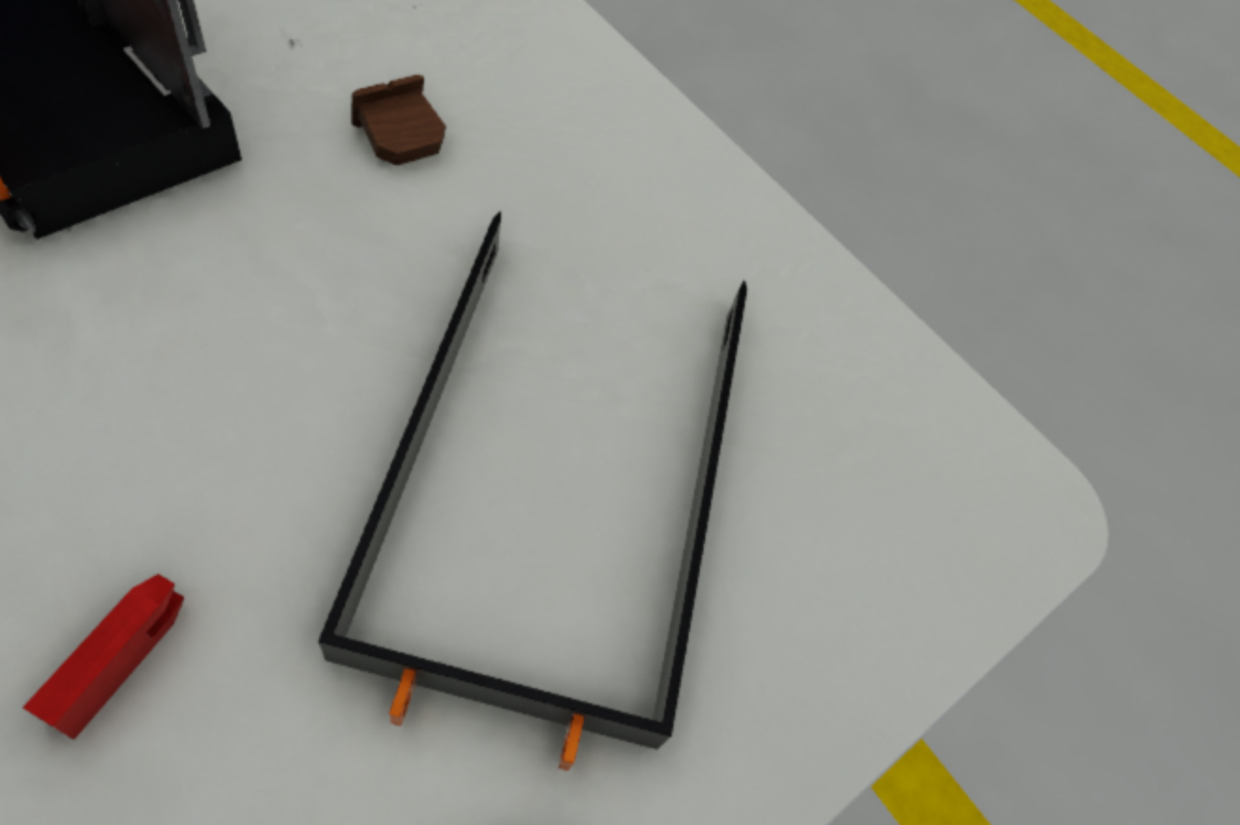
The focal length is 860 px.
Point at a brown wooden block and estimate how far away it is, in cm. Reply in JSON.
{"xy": [398, 141], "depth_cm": 43.7}
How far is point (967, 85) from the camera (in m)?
1.740
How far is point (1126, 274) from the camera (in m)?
1.521
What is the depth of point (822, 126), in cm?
159.4
